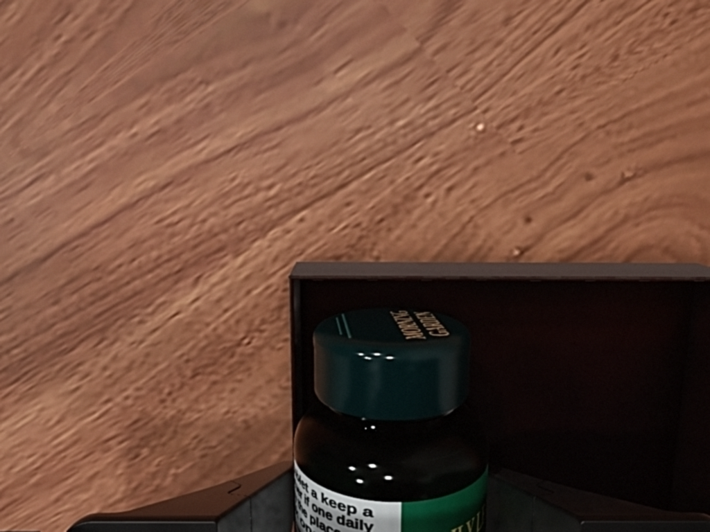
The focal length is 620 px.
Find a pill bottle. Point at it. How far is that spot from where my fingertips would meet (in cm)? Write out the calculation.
Where the fingertips would meet: at (383, 472), depth ≈ 18.4 cm
Pill bottle: at (375, 373), depth ≈ 13.6 cm
Forward = object depth − fingertip depth = 13.6 − 18.4 = -4.8 cm
Right of the fingertips ≈ -0.4 cm
Down from the fingertips ≈ -3.8 cm
Straight-line distance = √(forward² + right² + down²) = √((-4.8)² + (-0.4)² + (-3.8)²) = 6.1 cm
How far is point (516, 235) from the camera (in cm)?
19.9
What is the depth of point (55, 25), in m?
0.187
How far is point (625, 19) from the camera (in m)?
0.187
